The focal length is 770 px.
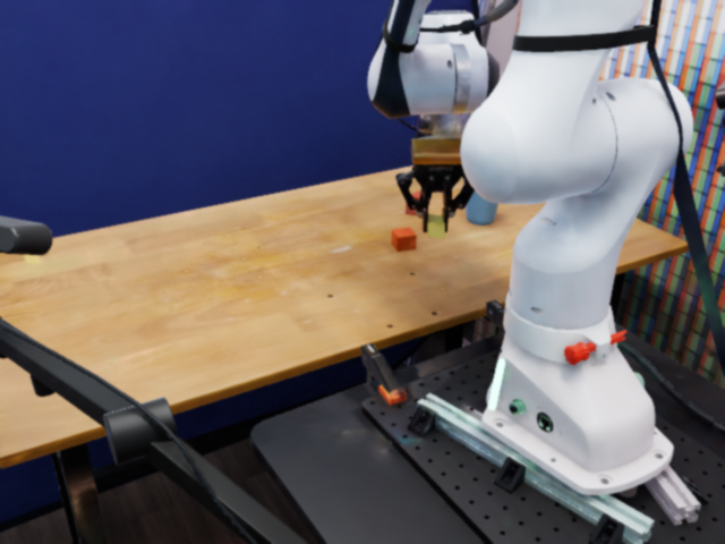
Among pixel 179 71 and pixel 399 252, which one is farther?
pixel 179 71

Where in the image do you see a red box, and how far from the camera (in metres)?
(401, 240), 1.393 metres

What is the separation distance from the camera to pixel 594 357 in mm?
822

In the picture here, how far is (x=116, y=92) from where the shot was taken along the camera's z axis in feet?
5.199

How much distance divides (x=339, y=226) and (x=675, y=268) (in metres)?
0.687

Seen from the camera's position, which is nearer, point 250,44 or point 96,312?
point 96,312

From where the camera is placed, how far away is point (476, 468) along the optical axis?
2.907ft

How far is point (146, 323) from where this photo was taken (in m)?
1.183

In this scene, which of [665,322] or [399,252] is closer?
[399,252]

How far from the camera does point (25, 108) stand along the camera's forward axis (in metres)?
1.518

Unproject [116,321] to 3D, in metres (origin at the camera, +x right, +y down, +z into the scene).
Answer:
(-0.381, 0.076, 1.188)

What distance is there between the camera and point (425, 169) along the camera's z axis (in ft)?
4.053

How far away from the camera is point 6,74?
148.4 cm

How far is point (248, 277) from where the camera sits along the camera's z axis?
4.318ft

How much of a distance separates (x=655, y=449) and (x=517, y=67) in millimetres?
444

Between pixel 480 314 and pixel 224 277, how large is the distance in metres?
0.438

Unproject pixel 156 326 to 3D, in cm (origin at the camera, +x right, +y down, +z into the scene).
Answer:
(-31.4, 8.4, 117.4)

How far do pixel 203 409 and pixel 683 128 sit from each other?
1463mm
